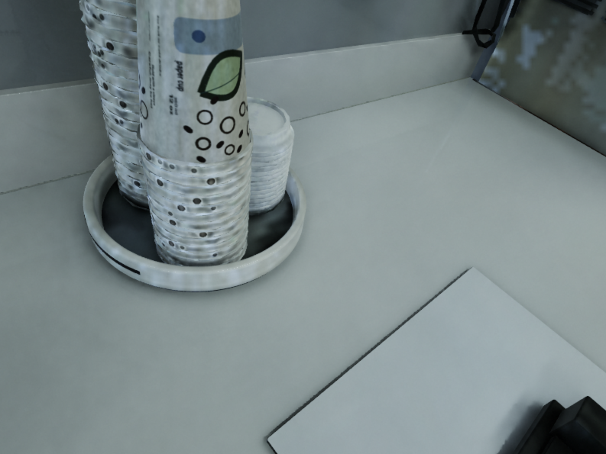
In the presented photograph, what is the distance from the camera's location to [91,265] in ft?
1.239

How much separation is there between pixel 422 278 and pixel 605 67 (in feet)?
2.024

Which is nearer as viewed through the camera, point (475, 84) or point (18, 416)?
point (18, 416)

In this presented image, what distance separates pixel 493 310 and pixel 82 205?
1.504ft

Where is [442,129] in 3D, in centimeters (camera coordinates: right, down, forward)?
(25.5, -17.7, 70.2)

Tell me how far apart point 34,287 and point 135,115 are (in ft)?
0.576

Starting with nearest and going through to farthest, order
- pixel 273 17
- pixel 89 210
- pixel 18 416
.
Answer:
pixel 18 416 < pixel 89 210 < pixel 273 17

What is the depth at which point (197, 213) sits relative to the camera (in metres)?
0.319

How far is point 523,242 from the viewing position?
512 millimetres

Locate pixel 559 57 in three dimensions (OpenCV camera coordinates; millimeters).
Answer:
(509, -334, 758)

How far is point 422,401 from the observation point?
32.4 centimetres

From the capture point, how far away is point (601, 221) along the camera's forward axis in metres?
0.580

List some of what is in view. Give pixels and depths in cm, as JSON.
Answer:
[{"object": "flat white board", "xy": [476, 348], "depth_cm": 37.1}, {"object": "round white tray", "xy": [278, 235], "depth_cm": 42.9}]

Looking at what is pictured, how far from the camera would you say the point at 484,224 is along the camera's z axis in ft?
1.720

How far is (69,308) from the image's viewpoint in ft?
1.124

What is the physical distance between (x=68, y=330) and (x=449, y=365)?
337 mm

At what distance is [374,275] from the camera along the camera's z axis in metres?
0.426

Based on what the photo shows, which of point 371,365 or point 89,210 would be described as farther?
point 89,210
